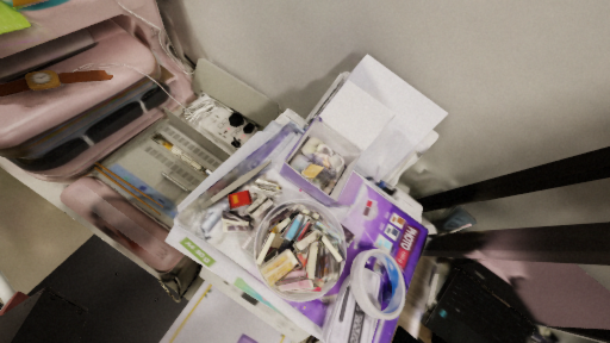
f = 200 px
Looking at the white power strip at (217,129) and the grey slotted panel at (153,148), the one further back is the white power strip.
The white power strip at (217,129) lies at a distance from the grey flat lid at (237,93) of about 0.144 m.
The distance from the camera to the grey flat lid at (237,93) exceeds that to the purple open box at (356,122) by 0.345 m.
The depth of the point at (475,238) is 0.335 m.
